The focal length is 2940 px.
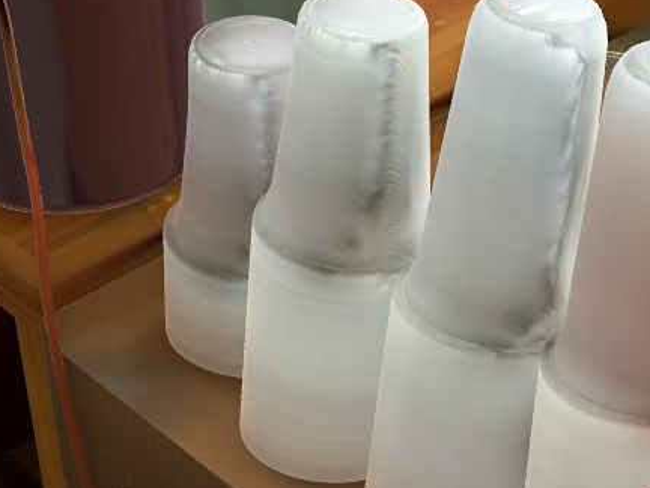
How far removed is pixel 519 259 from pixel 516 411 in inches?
2.89

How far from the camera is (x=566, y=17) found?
4.052 ft

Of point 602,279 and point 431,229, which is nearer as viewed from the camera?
point 602,279

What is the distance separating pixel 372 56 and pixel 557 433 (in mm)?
189

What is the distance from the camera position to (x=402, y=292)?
4.322 feet

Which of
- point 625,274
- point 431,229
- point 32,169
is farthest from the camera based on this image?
point 32,169

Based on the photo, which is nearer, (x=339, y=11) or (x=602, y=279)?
(x=602, y=279)

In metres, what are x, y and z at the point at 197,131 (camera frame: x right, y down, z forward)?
(-0.062, -0.054, 1.426)

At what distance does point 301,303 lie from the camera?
53.40 inches

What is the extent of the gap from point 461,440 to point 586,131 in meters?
0.154

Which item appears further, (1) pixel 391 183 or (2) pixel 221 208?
(2) pixel 221 208

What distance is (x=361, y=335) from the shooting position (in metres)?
1.361

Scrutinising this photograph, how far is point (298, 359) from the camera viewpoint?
4.504 feet

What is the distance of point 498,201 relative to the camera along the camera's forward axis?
125.9cm

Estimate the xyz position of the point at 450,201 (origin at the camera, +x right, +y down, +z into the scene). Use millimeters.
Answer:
(54, -19, 1274)

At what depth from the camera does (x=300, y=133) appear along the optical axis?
1329 mm

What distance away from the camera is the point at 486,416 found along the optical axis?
51.18 inches

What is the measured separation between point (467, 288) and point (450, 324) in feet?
0.063

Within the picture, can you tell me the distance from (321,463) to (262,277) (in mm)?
98

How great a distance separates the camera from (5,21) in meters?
1.377

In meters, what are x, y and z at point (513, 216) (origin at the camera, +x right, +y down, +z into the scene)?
(0.081, -0.012, 1.261)

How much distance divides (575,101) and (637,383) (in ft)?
0.401

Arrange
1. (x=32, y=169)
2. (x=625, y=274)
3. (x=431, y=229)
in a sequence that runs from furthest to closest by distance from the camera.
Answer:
(x=32, y=169) → (x=431, y=229) → (x=625, y=274)
